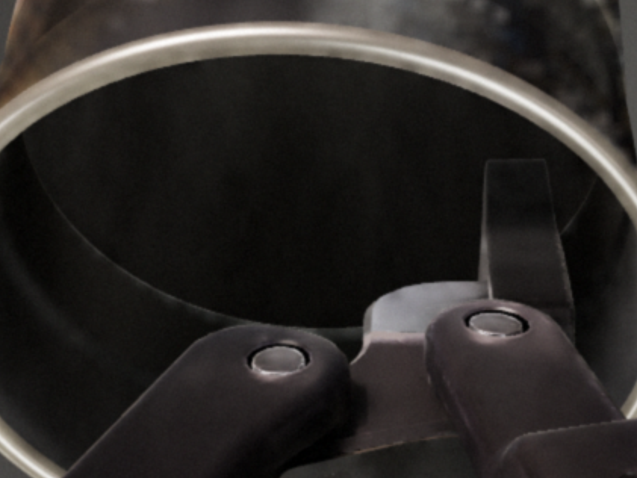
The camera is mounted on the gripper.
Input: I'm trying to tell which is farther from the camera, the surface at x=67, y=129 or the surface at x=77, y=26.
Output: the surface at x=67, y=129
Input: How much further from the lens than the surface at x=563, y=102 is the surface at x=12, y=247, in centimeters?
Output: 3.9 centimetres
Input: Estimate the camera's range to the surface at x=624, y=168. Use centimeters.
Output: 14.0 centimetres
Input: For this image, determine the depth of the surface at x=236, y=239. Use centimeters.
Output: 22.4 centimetres
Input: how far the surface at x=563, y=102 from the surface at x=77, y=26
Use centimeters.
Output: 4.9 centimetres
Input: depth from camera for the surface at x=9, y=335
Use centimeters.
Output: 17.7 centimetres
